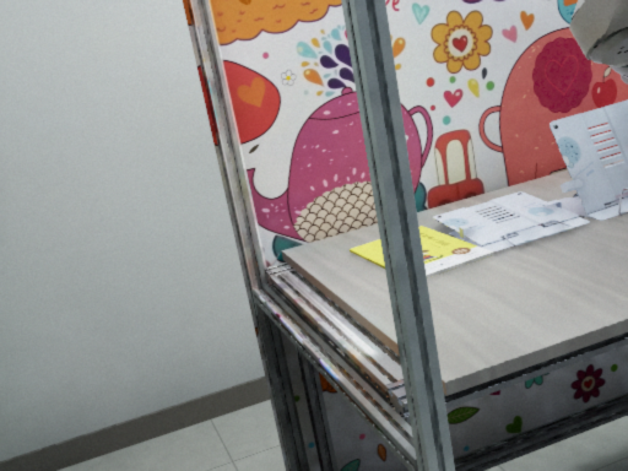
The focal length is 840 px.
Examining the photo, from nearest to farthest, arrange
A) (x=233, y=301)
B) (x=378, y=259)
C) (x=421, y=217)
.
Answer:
(x=378, y=259) < (x=421, y=217) < (x=233, y=301)

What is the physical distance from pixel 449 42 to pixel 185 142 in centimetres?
97.7

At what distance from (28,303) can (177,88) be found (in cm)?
74.7

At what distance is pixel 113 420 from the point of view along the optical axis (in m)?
2.566

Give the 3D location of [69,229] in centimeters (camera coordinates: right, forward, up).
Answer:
(-69.7, 239.5, 1.6)

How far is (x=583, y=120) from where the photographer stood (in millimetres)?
1617

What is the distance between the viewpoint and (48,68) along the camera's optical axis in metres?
2.280

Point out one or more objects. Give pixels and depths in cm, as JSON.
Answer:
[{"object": "white folding reading stand", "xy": [476, 228], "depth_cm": 157.5}]

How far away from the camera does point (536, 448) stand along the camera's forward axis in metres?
1.950

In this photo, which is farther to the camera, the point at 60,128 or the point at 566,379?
the point at 60,128

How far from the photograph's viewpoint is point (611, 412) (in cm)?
200.3

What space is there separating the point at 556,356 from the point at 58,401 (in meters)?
1.783

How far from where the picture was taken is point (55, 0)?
2249 mm

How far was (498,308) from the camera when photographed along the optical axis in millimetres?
1253

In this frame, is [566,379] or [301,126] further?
[566,379]

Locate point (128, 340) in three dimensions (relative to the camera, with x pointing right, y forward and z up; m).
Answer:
(-0.559, 2.526, -0.315)

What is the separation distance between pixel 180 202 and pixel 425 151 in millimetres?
954

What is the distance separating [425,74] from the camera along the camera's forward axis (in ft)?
5.688
